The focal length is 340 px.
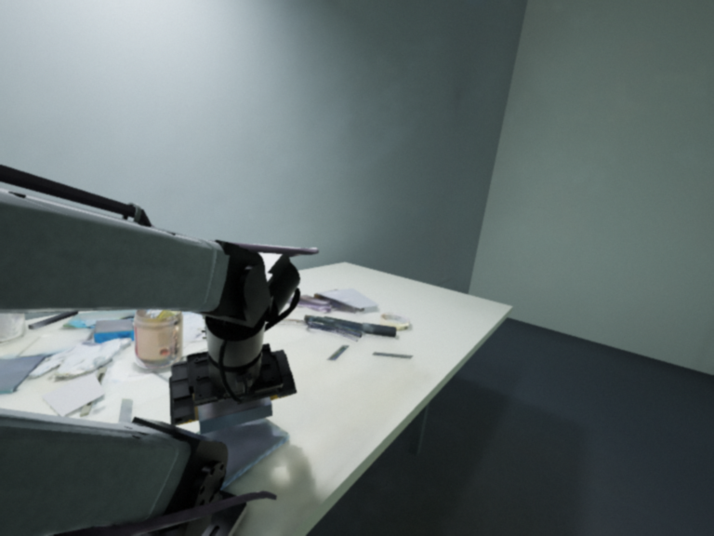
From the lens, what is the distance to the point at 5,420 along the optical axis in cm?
15.8

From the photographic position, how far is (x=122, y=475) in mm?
213

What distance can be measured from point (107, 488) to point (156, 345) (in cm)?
47.0

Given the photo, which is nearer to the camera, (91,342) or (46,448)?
(46,448)

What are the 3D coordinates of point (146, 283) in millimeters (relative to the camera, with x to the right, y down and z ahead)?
(-127, 9, 205)

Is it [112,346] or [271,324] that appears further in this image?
[112,346]

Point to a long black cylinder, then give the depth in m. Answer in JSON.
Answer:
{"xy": [380, 329], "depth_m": 0.881}

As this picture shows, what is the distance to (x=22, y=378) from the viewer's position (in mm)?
558

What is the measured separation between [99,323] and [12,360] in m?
0.148

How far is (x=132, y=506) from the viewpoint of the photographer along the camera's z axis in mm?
223

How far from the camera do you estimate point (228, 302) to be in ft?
0.905

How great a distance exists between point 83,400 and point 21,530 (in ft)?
1.481

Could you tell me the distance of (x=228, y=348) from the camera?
327mm

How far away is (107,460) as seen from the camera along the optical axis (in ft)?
0.662

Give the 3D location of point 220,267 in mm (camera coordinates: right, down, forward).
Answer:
(-103, 0, 258)

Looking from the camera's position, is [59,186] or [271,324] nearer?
[59,186]

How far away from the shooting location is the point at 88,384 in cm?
56.0

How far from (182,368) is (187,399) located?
0.037m
